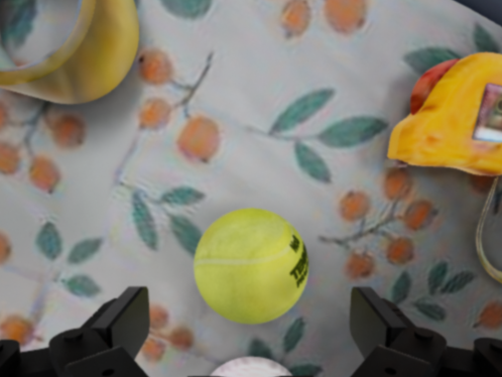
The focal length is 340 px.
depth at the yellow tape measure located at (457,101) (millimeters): 187
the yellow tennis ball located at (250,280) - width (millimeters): 62
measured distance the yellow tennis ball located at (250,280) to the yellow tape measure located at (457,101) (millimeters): 150
